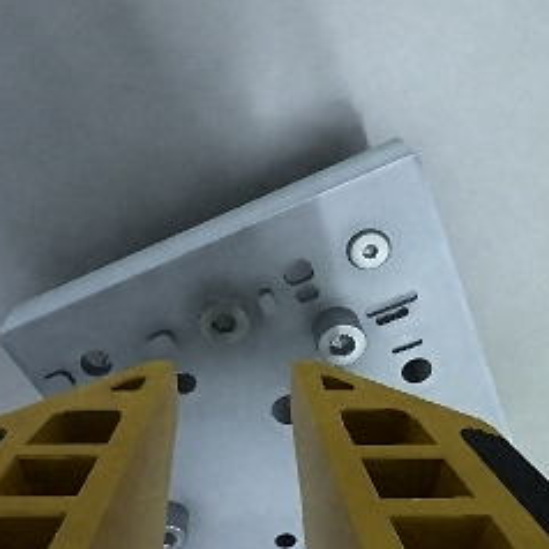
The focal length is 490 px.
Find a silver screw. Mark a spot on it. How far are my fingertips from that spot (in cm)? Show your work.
Where the fingertips would meet: pixel (231, 380), depth ≈ 10.1 cm
Silver screw: pixel (358, 250), depth ≈ 11.9 cm
Ahead = object depth − fingertip depth = 11.9 − 10.1 = 1.8 cm
Right of the fingertips ≈ 3.1 cm
Down from the fingertips ≈ -2.6 cm
Straight-line distance = √(ahead² + right² + down²) = √(1.8² + 3.1² + (-2.6)²) = 4.4 cm
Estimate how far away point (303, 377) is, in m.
0.088
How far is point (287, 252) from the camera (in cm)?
12.2
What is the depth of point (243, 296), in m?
0.127
